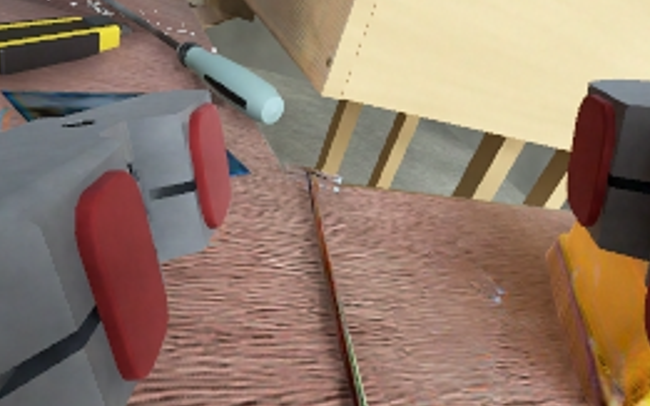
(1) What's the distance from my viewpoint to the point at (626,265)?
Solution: Maybe 20.8 centimetres.
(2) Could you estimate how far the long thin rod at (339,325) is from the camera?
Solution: 18.4 centimetres.
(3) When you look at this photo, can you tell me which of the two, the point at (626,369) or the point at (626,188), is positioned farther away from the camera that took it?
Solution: Looks like the point at (626,369).
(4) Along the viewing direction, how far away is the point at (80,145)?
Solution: Looks like 7.8 centimetres.
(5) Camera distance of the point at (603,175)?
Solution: Its depth is about 10.4 centimetres.
